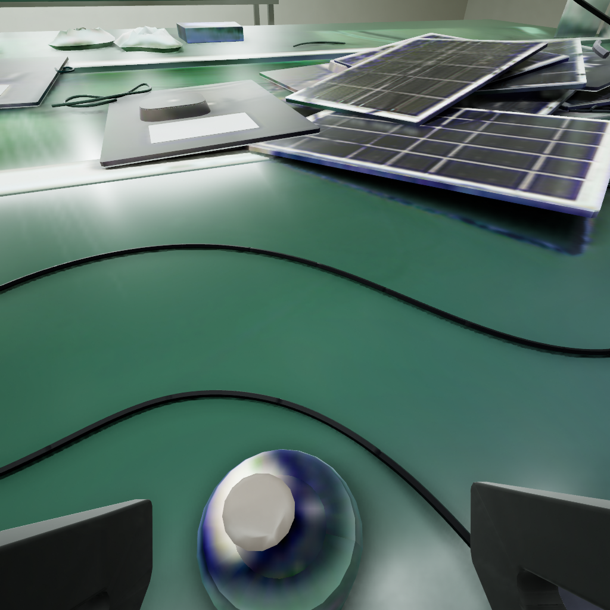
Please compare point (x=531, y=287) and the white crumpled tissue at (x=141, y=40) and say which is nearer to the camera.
point (x=531, y=287)
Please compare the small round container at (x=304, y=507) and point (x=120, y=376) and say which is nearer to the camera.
the small round container at (x=304, y=507)
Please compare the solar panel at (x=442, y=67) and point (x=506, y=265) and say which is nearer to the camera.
point (x=506, y=265)
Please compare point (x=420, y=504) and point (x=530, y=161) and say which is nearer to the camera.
point (x=420, y=504)
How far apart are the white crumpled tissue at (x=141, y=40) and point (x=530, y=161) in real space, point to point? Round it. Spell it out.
sixty-nine centimetres
